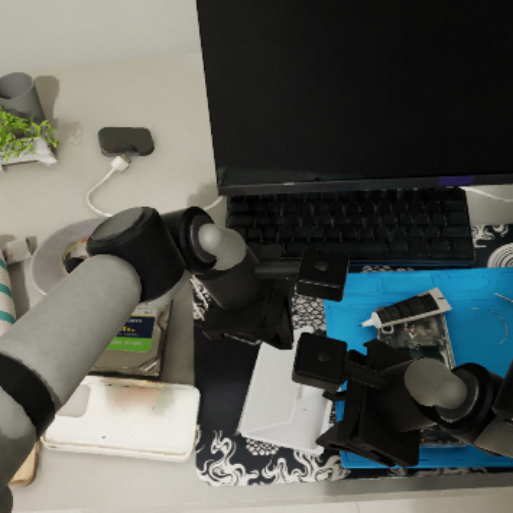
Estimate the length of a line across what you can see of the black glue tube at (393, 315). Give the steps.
True span ~ 10.5 cm
Opposite edges: (360, 326), (445, 298)
Span in the image = sqrt((445 - 360)**2 + (326 - 298)**2) = 89 px
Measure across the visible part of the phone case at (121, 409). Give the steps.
True span ~ 8.6 cm
Opposite edges: (117, 455), (124, 378)
Span in the image = sqrt((124 - 117)**2 + (455 - 378)**2) = 77 px
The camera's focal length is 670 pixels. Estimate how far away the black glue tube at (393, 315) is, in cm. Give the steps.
Depth = focal length * true span / span in the image = 670 * 10.5 / 89 = 79.0 cm
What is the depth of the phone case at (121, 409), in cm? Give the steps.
Depth = focal length * true span / span in the image = 670 * 8.6 / 77 = 74.8 cm
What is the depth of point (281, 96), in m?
0.678
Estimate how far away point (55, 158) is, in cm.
98.0
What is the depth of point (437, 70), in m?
0.647
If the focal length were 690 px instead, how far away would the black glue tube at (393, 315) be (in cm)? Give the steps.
Depth = focal length * true span / span in the image = 690 * 10.5 / 89 = 81.4 cm
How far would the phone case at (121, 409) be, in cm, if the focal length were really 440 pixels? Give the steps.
Depth = focal length * true span / span in the image = 440 * 8.6 / 77 = 49.1 cm
